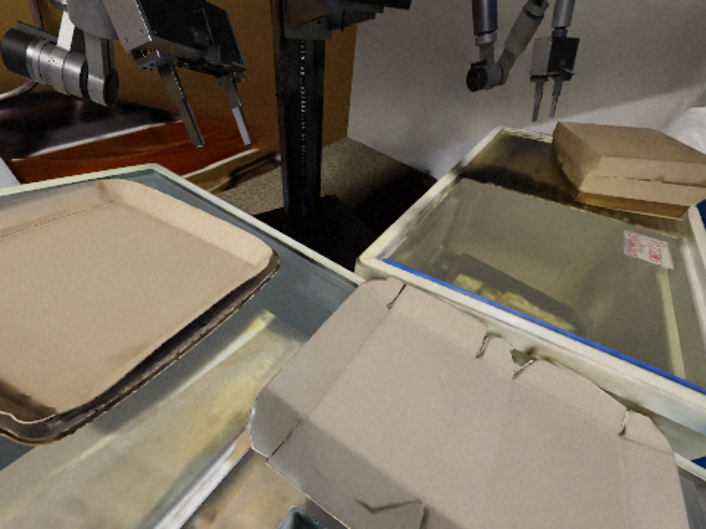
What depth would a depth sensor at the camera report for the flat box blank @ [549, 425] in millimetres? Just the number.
397
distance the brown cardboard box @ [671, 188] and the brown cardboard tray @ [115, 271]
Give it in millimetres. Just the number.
1168
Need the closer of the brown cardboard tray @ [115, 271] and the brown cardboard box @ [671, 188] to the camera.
brown cardboard tray
